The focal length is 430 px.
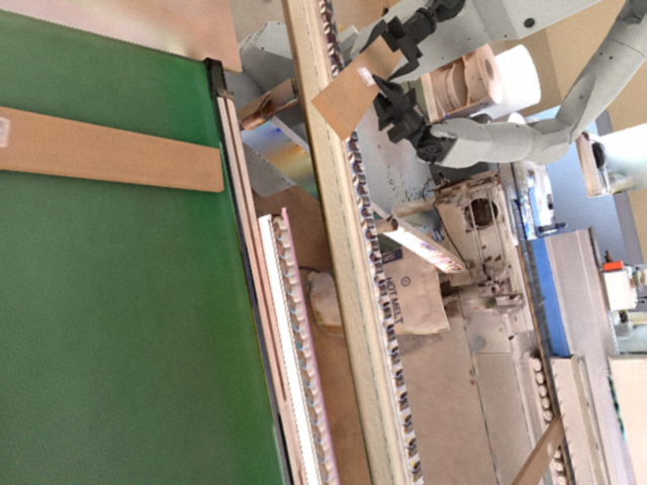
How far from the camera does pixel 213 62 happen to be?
0.88 m

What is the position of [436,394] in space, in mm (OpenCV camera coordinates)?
(547, 738, 2089)

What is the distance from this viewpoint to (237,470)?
0.75m

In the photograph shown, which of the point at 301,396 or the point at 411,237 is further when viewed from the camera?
the point at 411,237

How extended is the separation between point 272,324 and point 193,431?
9.35 inches

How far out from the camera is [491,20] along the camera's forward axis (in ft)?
3.72

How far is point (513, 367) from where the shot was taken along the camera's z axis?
6.020ft

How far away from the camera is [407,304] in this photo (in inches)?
77.06

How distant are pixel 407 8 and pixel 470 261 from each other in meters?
1.11

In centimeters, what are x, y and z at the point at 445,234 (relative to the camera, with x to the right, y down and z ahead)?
(56.7, -3.5, 200.6)

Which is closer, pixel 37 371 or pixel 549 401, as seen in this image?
pixel 37 371

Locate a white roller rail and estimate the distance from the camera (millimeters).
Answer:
(295,305), 846 millimeters

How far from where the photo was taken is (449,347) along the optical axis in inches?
79.66

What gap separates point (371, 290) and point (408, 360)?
136.6 centimetres

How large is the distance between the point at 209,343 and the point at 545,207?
2164 millimetres

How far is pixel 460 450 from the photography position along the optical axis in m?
2.03

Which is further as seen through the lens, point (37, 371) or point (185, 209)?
point (185, 209)

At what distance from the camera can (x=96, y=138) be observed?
2.152 feet
